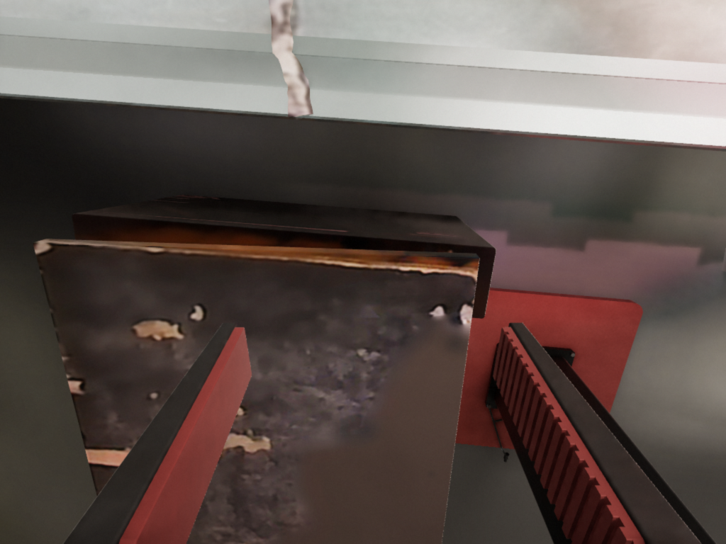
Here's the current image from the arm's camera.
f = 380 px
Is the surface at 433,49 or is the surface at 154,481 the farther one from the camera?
the surface at 433,49
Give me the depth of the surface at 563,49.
252 millimetres
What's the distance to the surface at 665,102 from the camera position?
249 millimetres
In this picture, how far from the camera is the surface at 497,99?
252 millimetres
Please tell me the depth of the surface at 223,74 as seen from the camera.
259 millimetres
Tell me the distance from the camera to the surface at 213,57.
262 millimetres
